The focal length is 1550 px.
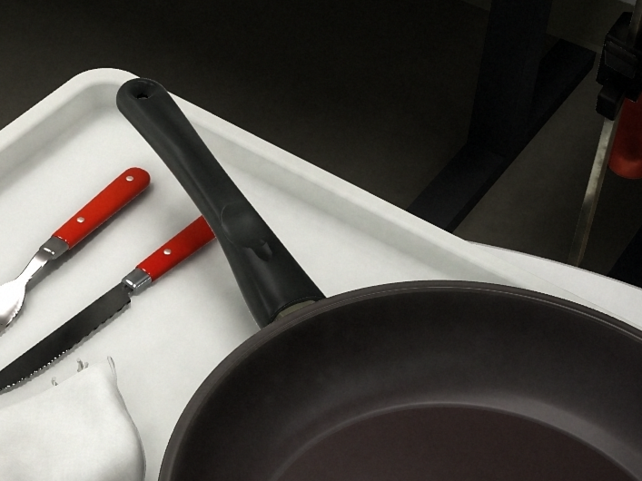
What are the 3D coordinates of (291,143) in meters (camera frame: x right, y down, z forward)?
(-0.041, -0.136, 2.173)

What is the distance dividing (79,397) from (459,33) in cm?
171.8

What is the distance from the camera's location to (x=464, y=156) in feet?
6.997

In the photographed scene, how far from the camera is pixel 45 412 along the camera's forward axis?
77.0 centimetres

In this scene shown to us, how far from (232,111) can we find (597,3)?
584mm

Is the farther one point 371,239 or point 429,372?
point 371,239

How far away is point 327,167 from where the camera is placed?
214.1 centimetres

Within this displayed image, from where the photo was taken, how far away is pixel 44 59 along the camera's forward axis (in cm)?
227.6

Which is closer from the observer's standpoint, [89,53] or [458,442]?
[458,442]

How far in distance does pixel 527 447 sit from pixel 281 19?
1.642 meters

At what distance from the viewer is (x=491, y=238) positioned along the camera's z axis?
6.752 ft

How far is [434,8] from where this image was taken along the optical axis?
2.448 meters

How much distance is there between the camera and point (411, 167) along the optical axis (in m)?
2.154

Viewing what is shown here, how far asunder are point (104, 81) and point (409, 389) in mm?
306

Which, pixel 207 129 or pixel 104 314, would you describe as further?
pixel 207 129

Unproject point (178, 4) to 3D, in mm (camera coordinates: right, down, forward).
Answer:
(-222, -368, 2407)

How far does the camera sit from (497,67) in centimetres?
205.6
